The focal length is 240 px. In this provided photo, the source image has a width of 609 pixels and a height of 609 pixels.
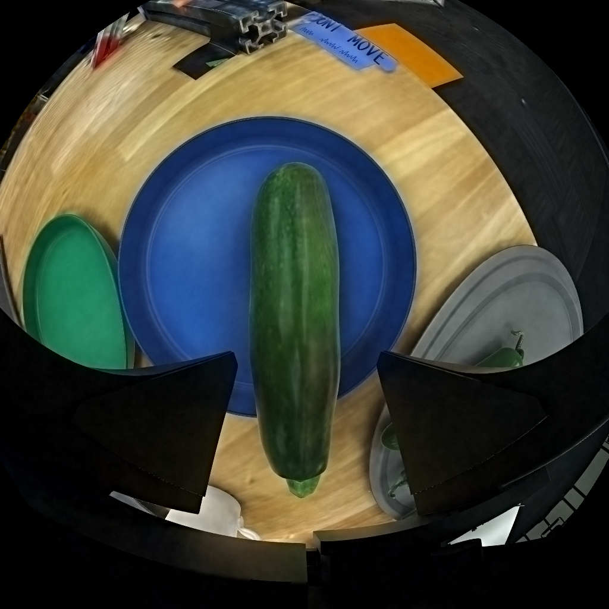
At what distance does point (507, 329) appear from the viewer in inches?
5.87

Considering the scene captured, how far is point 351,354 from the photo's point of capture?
14.7 cm

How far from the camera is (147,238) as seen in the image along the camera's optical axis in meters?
0.133

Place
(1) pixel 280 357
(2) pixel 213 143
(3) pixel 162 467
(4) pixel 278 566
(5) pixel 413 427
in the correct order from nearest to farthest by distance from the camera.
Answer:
1. (4) pixel 278 566
2. (3) pixel 162 467
3. (5) pixel 413 427
4. (1) pixel 280 357
5. (2) pixel 213 143

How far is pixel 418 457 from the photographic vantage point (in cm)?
6.5

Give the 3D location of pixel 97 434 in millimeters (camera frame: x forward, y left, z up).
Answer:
(27, 39, -24)

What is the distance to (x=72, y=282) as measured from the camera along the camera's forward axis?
13.6 centimetres

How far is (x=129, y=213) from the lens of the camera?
11.3 cm

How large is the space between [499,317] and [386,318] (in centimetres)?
11.1

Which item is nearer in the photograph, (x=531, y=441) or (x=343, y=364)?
(x=531, y=441)

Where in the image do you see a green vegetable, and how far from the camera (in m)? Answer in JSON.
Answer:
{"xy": [279, 223], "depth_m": 0.097}

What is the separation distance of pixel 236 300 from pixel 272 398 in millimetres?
69

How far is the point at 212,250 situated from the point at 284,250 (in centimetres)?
6.5

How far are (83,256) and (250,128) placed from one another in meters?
0.169

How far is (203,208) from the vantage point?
0.133 meters

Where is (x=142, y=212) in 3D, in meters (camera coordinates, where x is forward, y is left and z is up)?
(0.122, 0.107, 0.061)

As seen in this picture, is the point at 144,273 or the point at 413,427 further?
the point at 144,273

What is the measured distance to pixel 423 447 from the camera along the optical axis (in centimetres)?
6.3
